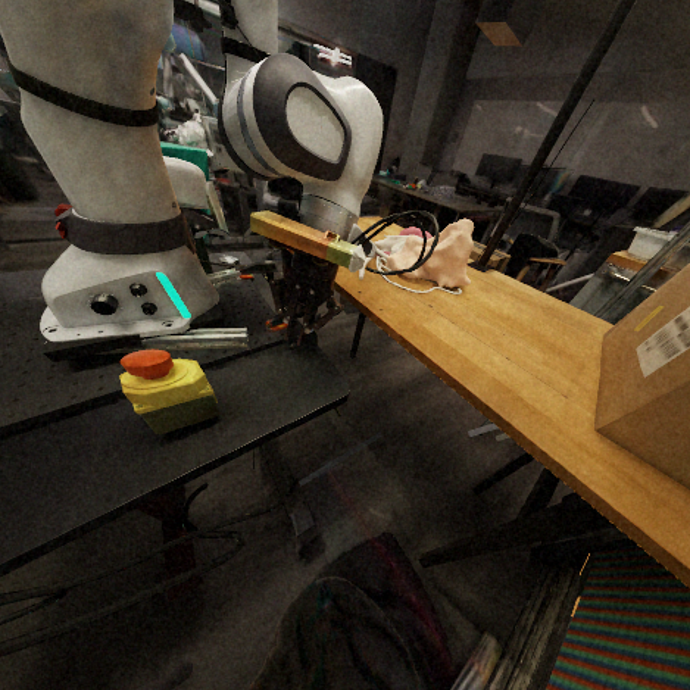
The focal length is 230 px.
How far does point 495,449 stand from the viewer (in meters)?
1.214

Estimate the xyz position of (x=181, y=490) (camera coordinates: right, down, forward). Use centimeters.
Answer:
(-58.6, 53.1, 84.1)

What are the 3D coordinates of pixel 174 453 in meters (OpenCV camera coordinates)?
(-0.206, 0.134, 0.285)

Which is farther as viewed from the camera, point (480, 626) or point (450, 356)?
point (480, 626)

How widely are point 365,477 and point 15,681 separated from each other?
107.5cm

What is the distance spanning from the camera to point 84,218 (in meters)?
0.286

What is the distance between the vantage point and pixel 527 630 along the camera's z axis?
70.0 cm

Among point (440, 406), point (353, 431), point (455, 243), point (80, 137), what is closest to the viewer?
point (80, 137)

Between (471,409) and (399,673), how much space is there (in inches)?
45.72

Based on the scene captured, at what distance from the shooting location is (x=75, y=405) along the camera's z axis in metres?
0.303

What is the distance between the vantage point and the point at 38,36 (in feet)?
0.628

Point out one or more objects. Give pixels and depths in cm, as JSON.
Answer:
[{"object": "emergency stop button", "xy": [146, 377], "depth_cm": 25.4}]

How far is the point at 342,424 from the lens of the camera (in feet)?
4.049

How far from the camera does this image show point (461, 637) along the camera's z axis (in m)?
0.702

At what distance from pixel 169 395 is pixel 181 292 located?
0.177 meters

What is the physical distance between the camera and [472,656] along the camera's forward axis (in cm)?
57.6

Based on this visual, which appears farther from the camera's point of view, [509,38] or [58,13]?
[58,13]

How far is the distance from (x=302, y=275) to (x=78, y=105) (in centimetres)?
25.1
